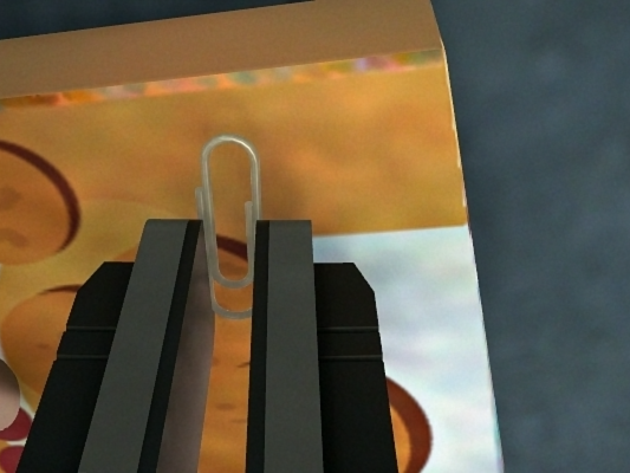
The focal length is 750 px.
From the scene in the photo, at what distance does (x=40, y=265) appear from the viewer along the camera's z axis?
109mm

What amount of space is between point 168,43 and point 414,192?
4.0cm

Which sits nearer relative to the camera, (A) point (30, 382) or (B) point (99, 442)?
(B) point (99, 442)

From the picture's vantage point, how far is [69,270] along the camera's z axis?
4.31 inches

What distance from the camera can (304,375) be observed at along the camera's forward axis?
0.071m

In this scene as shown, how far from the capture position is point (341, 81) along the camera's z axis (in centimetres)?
9.0

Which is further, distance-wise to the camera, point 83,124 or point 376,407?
point 83,124

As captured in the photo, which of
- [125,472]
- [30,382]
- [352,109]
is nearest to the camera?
[125,472]

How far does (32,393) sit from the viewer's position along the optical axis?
12.5cm

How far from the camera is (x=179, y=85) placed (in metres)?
0.092

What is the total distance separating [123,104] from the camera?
0.307 ft

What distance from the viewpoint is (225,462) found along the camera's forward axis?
0.133 metres

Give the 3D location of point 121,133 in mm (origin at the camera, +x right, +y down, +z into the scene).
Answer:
(-25, -13, 96)

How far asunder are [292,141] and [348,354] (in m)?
0.030

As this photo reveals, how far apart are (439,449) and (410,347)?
0.025m

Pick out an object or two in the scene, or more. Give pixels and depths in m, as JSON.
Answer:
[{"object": "silver paperclip", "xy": [203, 205], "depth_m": 0.089}]

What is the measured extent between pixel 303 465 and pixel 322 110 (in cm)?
4.5

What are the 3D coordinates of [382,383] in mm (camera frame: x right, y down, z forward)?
(7, 15, 76)
